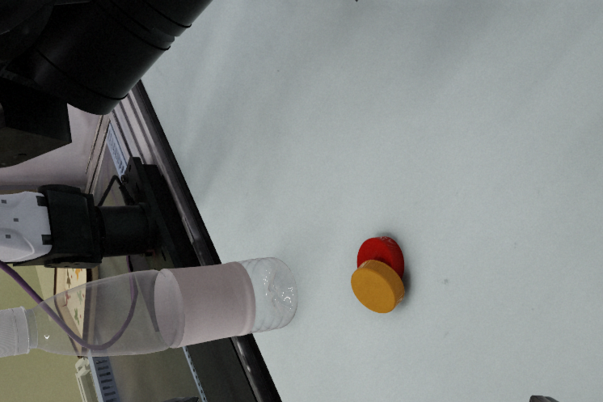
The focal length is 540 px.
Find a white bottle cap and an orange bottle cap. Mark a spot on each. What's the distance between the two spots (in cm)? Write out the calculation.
White bottle cap: at (10, 328), depth ≈ 35.9 cm
Orange bottle cap: at (381, 286), depth ≈ 38.1 cm
Offset across the image ≈ 24.7 cm
Depth offset = 38.1 − 35.9 = 2.2 cm
Straight-line distance = √(offset across the image² + depth offset²) = √(24.7² + 2.2²) = 24.8 cm
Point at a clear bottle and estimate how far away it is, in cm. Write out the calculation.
Position in the image: (141, 315)
Edge pixels: (27, 328), (297, 290)
Size in pixels = √((297 − 27)² + (328 − 290)²) = 273 px
Actual size ≈ 20.3 cm
Distance from the camera = focal length × actual size ÷ size in pixels = 540 × 20.3 ÷ 273 = 40.2 cm
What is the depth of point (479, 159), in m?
0.334
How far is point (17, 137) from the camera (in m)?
0.250
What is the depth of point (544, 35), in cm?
29.6
